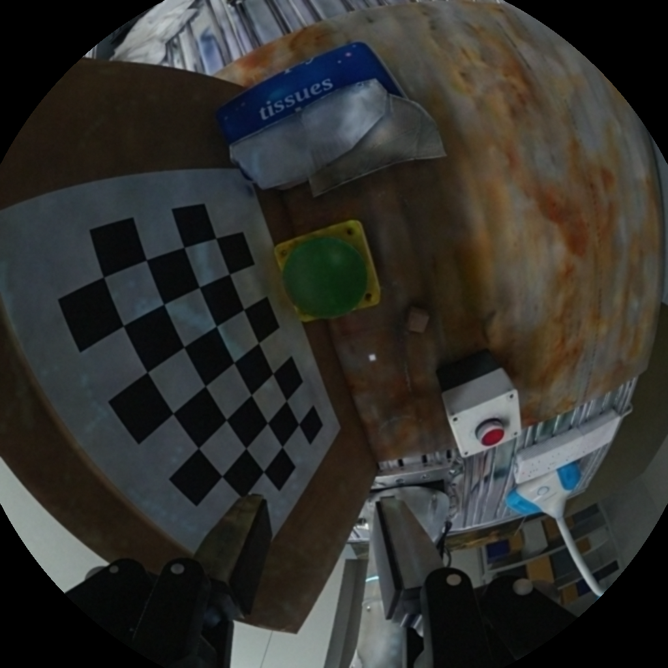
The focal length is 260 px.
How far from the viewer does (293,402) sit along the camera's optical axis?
0.745ft

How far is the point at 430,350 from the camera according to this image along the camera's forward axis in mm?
283

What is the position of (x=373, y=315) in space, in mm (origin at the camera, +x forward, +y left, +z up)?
(277, -43, 20)

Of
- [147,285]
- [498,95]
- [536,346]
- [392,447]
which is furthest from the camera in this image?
[392,447]

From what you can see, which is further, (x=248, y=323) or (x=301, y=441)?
(x=301, y=441)

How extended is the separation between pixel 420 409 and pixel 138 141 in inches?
15.77

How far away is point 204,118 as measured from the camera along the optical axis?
0.482 feet

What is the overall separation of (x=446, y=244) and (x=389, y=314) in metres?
0.10

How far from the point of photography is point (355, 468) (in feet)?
1.04

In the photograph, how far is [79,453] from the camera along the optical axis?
73 millimetres

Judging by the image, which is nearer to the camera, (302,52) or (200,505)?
(200,505)

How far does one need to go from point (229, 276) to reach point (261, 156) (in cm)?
9.0

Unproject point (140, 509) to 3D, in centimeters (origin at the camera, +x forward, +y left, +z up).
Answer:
(9.3, 11.0, -10.0)

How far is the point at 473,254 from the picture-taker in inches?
9.04

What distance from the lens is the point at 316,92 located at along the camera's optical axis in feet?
0.40

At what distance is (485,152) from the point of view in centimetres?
18.1

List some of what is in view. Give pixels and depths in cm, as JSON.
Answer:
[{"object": "yellow box", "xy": [338, 273], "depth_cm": 16.9}, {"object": "small wooden cube", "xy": [411, 319], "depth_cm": 25.1}, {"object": "blue tissue pack", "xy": [340, 60], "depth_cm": 10.9}, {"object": "white power strip", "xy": [597, 428], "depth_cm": 25.7}]

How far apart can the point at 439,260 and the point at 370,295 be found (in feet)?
0.32
